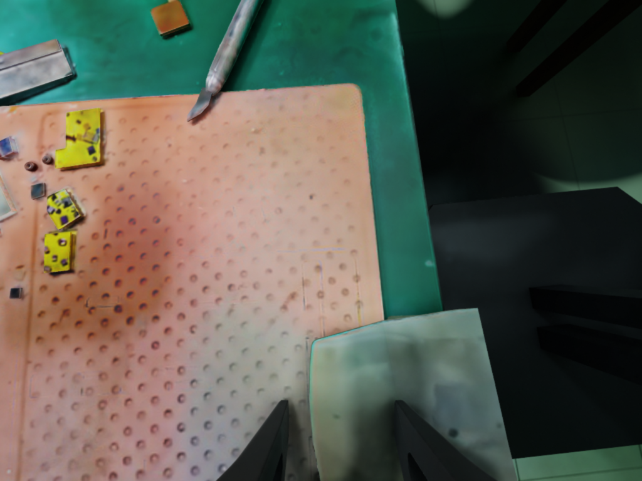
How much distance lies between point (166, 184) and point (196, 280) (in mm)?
43

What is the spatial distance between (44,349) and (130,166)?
7.9 centimetres

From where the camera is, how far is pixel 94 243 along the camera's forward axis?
9.9cm

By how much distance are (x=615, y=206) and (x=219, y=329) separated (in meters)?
0.952

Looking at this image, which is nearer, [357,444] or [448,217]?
[357,444]

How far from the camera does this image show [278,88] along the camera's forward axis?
0.107 m

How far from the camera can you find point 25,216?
100 mm

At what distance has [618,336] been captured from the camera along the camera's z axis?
472mm

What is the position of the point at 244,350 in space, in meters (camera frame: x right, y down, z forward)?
(-0.030, 0.043, 0.094)

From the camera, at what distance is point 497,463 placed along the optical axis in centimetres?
8.5

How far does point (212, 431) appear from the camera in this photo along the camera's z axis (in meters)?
0.091

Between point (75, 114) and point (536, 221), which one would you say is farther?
point (536, 221)

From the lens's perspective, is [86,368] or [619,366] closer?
[86,368]

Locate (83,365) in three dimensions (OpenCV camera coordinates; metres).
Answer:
(-0.092, 0.049, 0.093)

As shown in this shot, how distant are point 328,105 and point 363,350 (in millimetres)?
104

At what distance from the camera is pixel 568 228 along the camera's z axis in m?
0.603

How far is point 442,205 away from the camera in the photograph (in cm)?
60.8
